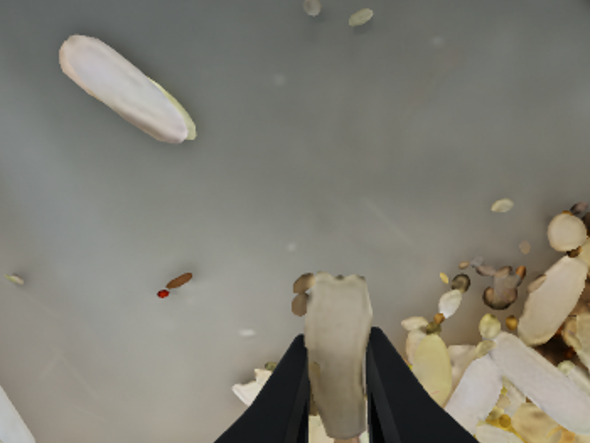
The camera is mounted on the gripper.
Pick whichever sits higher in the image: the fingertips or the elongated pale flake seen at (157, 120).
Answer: the elongated pale flake seen at (157, 120)
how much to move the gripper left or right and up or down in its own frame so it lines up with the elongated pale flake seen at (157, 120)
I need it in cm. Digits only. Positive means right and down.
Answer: -5.6, -4.4
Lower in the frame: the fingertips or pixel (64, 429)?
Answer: pixel (64, 429)
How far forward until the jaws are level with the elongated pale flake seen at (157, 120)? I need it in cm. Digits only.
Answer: 5.5
